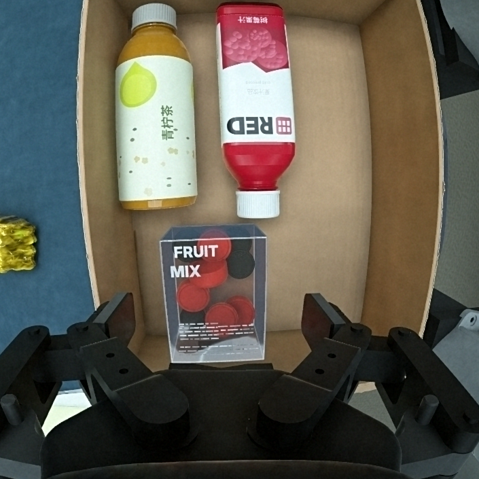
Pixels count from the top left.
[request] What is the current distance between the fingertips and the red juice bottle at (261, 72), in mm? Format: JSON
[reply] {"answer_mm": 179}
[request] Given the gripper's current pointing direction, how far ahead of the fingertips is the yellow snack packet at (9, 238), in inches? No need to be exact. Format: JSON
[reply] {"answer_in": 5}
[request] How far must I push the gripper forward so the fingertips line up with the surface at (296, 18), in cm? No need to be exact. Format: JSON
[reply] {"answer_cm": 15}
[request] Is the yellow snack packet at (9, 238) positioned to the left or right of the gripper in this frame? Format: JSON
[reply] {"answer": "left"}
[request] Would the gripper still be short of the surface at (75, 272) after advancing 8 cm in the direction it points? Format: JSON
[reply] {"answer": true}
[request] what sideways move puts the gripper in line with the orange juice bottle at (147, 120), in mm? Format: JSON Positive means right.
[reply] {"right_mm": -52}
